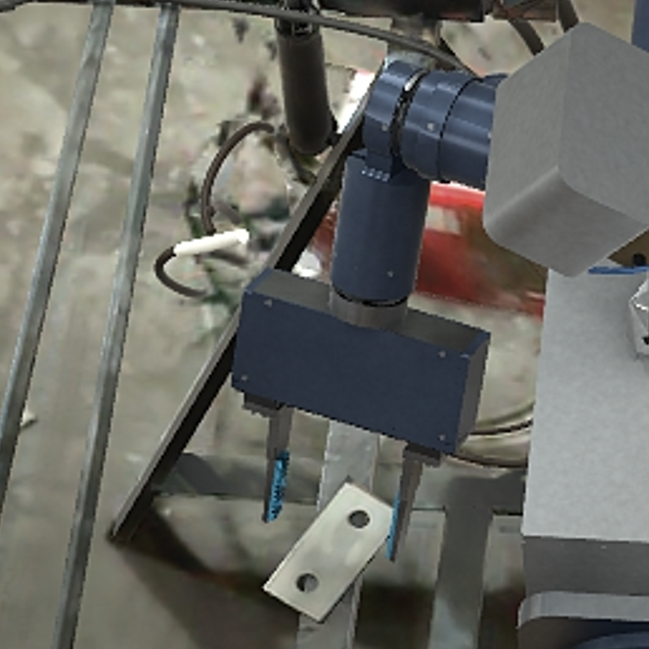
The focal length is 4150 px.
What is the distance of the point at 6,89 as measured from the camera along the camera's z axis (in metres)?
4.077

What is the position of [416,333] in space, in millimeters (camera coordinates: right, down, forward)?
(60, 6, 2705)

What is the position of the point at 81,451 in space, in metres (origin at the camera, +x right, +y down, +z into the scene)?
(-0.224, 0.117, 3.845)

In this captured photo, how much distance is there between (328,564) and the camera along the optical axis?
2.801 meters

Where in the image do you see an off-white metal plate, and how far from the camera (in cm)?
(338, 549), 280.7 cm

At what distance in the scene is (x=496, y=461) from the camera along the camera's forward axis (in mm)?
3790

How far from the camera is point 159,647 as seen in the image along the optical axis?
12.225ft

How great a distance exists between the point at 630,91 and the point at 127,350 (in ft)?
5.714

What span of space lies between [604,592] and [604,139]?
0.284 m

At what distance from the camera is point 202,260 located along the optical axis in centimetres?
394.8

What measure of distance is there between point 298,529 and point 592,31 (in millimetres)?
1623

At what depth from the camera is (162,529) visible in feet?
12.441

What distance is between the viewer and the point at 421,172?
8.655 feet

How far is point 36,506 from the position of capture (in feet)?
12.521
